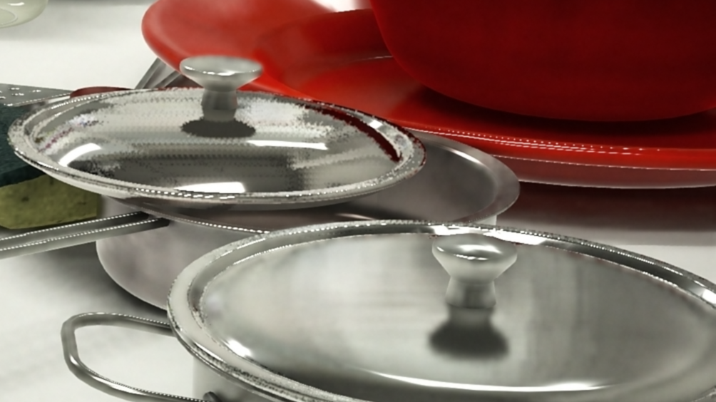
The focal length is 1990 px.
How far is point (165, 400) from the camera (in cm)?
30.8
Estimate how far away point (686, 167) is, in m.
0.49
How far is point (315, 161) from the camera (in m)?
0.43
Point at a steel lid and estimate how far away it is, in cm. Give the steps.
Pixel: (109, 157)
Endpoints: (8, 132), (411, 132)
Span in pixels = 411 - 8 = 403 px
Real span ≈ 9.5 cm
Distance from the camera = focal length · real span / span in pixels = 1990 · 9.5 / 403 = 46.9 cm
